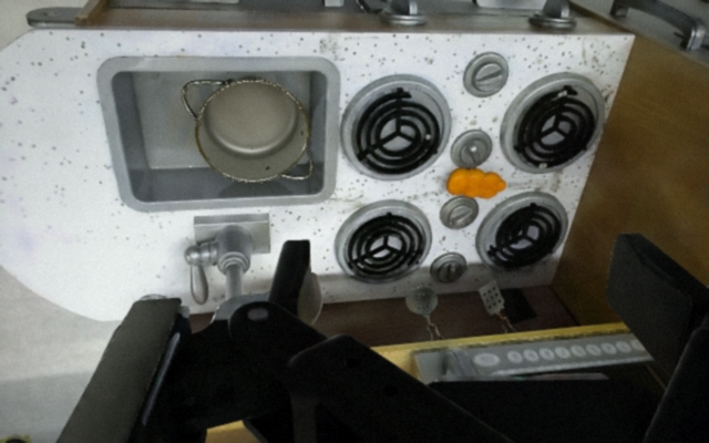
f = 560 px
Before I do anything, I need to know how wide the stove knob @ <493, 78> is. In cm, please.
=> 3 cm
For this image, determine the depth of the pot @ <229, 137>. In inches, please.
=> 28 in
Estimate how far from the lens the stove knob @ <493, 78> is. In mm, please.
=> 632 mm
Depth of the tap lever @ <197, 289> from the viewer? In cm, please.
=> 67 cm
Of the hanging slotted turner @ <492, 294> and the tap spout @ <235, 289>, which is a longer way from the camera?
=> the hanging slotted turner
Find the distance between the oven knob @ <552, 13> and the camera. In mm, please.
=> 677 mm
